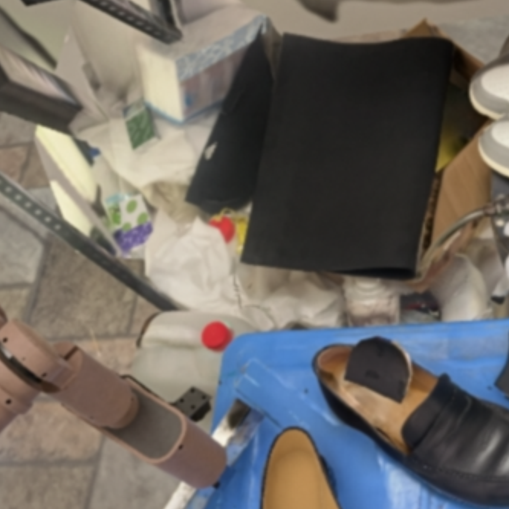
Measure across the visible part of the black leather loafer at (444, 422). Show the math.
Physical size ≈ 9.9 cm
Edge pixels: (416, 475), (462, 389)
Size in the image = √((462 − 416)² + (475 − 389)²) = 98 px
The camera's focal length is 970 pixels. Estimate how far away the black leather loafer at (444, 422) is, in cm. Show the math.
Depth = focal length × physical size / size in the image = 970 × 9.9 / 98 = 98.0 cm
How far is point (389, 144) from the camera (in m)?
1.434
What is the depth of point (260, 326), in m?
1.470
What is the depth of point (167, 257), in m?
1.618
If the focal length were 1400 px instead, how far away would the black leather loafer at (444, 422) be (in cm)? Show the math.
Depth = focal length × physical size / size in the image = 1400 × 9.9 / 98 = 141.4 cm
